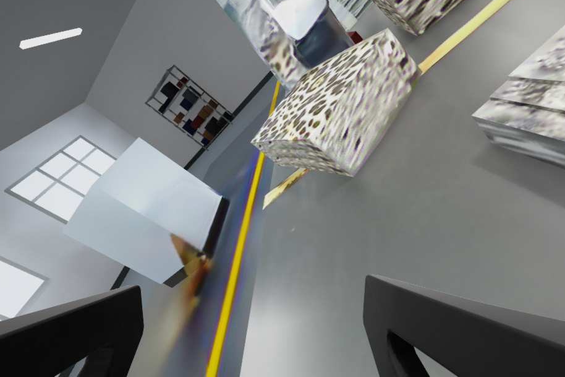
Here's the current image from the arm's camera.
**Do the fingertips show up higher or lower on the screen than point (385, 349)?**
higher

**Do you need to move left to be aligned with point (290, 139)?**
no

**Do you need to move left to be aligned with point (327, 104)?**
no

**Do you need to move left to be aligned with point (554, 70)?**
no

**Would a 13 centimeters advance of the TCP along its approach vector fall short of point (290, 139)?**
yes

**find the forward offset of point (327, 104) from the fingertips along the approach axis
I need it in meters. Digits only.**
0.225

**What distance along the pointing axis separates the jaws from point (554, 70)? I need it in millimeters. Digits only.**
85

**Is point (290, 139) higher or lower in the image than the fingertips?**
higher

